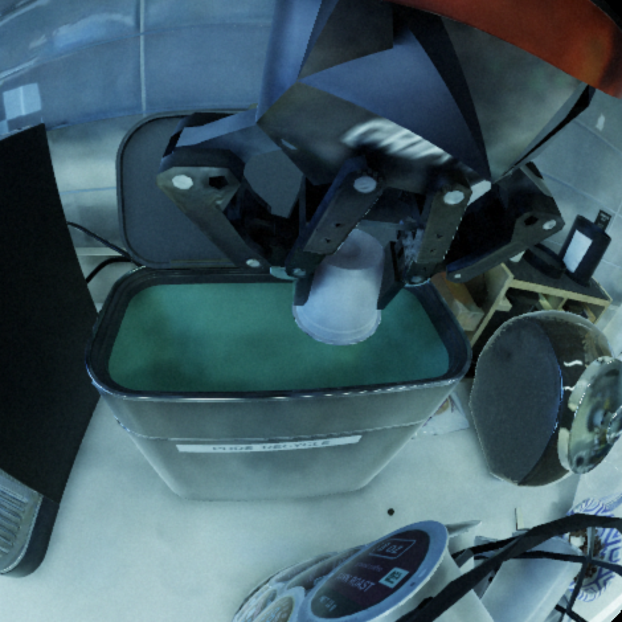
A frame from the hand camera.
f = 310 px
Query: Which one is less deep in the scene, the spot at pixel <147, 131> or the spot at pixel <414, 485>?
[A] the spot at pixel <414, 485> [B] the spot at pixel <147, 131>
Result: [B]
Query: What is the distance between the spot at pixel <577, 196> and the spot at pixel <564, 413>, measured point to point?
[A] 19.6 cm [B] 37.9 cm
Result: [B]
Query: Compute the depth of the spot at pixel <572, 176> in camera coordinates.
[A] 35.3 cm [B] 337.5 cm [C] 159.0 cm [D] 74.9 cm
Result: [A]
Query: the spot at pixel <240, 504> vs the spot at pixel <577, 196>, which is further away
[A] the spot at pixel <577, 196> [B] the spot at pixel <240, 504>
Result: [A]
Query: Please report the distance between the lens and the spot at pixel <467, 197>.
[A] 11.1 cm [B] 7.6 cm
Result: [B]
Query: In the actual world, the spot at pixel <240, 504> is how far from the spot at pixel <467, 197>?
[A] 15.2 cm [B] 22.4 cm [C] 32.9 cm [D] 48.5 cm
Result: [C]
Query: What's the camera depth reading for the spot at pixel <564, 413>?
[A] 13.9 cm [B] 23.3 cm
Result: [B]
